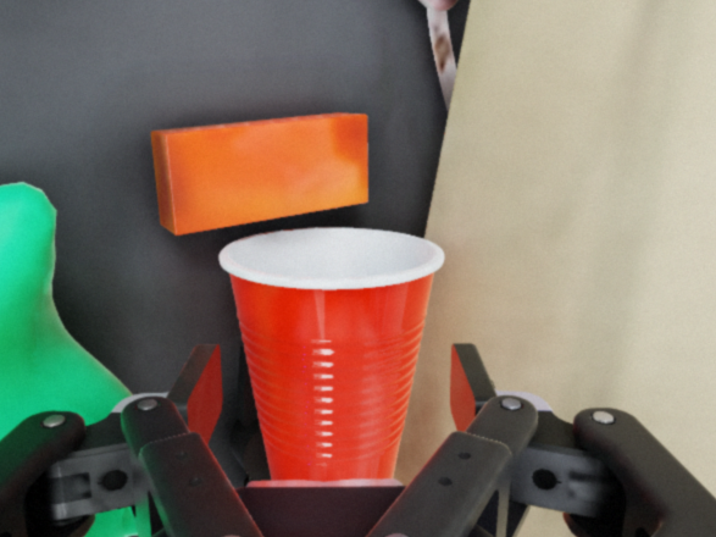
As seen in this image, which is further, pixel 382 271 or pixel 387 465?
pixel 382 271

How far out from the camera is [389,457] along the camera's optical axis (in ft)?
0.706

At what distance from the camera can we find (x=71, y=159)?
0.644 feet

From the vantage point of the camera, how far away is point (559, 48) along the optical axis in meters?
0.203

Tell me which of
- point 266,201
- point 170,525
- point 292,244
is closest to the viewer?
point 170,525

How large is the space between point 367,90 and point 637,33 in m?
0.100

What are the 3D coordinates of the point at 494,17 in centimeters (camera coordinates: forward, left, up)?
(21.0, -4.7, 8.7)

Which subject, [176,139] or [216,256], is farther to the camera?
[216,256]

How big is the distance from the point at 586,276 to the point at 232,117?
0.446ft

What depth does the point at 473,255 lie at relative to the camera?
8.74 inches

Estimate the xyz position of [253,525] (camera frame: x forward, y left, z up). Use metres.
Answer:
(0.096, 0.016, -0.040)

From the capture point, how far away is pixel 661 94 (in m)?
0.192

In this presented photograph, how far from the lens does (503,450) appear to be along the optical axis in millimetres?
116

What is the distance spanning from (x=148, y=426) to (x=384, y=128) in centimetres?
16.5

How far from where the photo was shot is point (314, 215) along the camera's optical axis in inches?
9.75

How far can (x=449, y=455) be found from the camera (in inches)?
4.47

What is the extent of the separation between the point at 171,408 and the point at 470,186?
13.1cm
